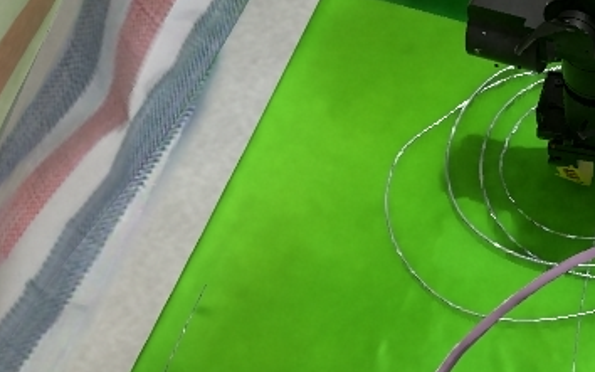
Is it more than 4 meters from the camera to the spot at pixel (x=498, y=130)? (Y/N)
N

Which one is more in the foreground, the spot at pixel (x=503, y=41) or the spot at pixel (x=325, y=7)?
The spot at pixel (x=503, y=41)

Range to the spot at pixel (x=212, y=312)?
1.86 meters

